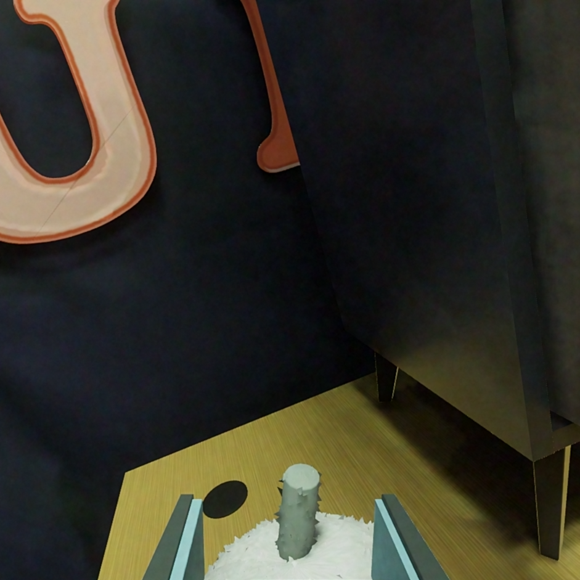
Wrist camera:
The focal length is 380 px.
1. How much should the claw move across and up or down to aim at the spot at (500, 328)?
right: 13.2 centimeters, up: 4.6 centimeters
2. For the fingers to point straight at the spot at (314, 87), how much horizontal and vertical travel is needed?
right: 3.9 centimeters, up: 24.2 centimeters
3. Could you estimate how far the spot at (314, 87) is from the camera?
36.0 centimeters
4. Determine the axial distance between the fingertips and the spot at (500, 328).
11.1 centimeters
